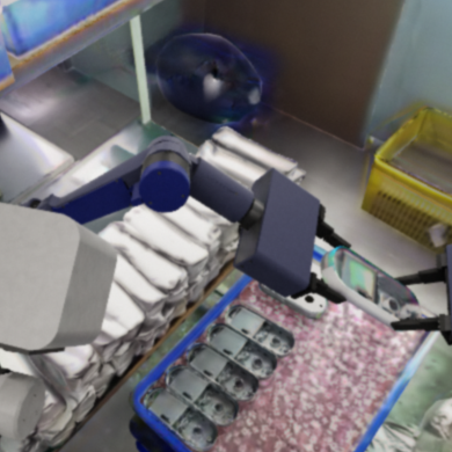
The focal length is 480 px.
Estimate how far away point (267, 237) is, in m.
0.57
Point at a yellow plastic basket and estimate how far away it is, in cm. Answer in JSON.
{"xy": [391, 184], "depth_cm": 185.7}
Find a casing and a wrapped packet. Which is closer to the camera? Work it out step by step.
Casing: at (214, 406), depth ≈ 102.7 cm
Wrapped packet: at (143, 252), depth ≈ 92.3 cm
Depths: 92.3 < 102.7
Answer: wrapped packet
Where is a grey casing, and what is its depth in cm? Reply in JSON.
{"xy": [373, 301], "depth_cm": 64.7}
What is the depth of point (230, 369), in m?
1.07
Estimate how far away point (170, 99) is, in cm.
238.3
